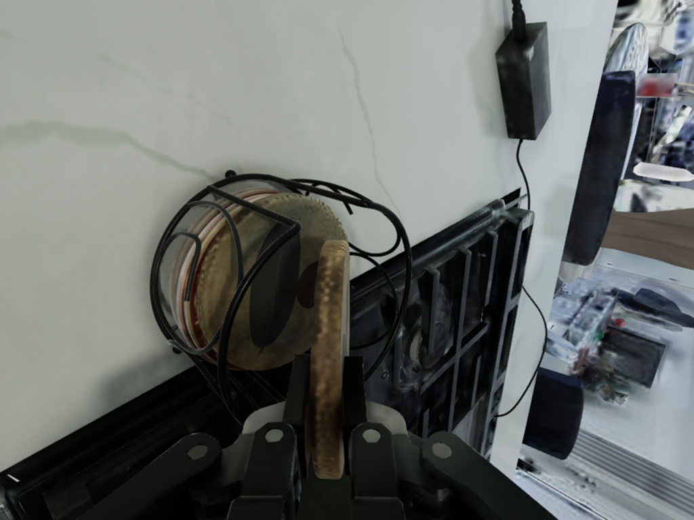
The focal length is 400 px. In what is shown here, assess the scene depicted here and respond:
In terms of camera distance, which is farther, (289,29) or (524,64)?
(524,64)

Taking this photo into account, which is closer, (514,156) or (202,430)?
(202,430)

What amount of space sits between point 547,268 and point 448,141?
51.2 centimetres

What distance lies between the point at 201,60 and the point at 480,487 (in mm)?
204

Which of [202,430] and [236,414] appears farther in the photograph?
[202,430]

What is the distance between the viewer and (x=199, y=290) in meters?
0.19

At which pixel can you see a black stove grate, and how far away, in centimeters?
[488, 241], 45.3 centimeters

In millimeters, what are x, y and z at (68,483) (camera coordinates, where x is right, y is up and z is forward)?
(-127, -102, 185)

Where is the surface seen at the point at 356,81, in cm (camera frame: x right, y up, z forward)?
(0.6, 12.0, 27.1)

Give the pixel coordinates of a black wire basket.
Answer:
[221,378]

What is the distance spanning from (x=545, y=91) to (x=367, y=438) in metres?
0.45

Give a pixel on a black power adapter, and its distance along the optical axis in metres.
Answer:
(528,61), 0.387 metres

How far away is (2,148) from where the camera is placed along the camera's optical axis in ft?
0.49

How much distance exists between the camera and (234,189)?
22.5 cm

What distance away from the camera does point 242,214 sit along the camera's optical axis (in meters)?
0.19

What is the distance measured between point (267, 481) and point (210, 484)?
17mm

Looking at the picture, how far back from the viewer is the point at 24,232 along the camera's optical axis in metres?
0.16

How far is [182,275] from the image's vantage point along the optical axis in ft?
0.62

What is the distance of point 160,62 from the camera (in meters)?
0.18

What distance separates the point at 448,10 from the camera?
1.070 ft
